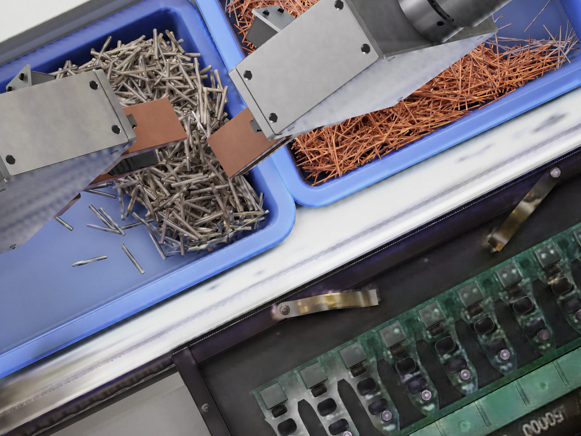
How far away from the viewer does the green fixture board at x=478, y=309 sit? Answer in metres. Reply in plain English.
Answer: The distance from the camera to the green fixture board at x=478, y=309 comes out to 1.26m.
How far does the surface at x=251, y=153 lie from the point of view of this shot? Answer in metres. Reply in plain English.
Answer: From the lens, the surface at x=251, y=153 is about 1.12m away.
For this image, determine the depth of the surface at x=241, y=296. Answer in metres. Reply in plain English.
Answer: Looking through the camera, the surface at x=241, y=296 is about 1.27m away.
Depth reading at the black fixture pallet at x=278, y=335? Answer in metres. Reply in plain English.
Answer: The distance between the lens and the black fixture pallet at x=278, y=335 is 1.26m.
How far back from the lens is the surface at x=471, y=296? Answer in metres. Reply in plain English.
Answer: From where the picture was taken, the surface at x=471, y=296 is about 1.26m away.
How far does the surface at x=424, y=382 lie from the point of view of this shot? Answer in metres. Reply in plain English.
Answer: The range from the camera to the surface at x=424, y=382 is 1.25m.
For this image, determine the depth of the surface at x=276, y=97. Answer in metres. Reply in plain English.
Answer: From where the picture was taken, the surface at x=276, y=97 is about 1.03m away.
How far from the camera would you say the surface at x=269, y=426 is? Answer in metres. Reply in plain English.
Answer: The range from the camera to the surface at x=269, y=426 is 1.25m.
